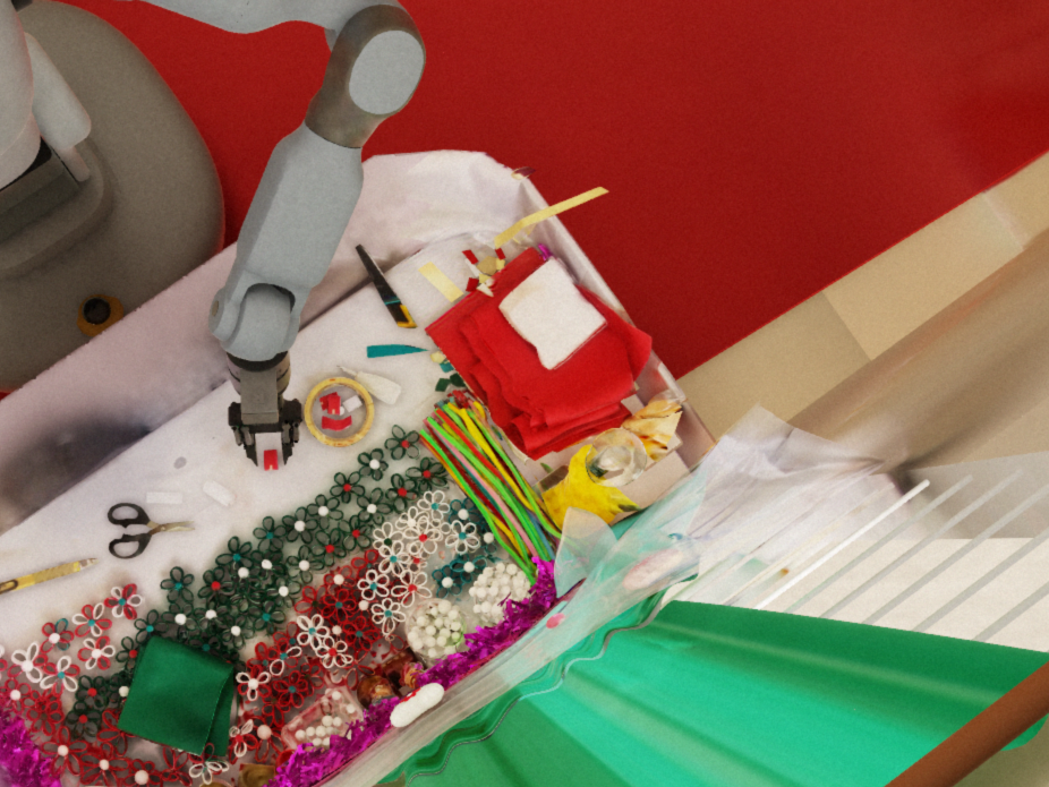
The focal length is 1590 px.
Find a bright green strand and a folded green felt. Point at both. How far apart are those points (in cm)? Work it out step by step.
Bright green strand: at (536, 541), depth ≈ 207.6 cm
Folded green felt: at (187, 693), depth ≈ 204.3 cm
Gap across the image ≈ 48.7 cm
Depth gap = 207.6 − 204.3 = 3.3 cm
Straight-line distance = √(gap across the image² + depth gap²) = √(48.7² + 3.3²) = 48.8 cm
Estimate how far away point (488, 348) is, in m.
2.117
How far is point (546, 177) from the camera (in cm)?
277.0
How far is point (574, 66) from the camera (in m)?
2.789
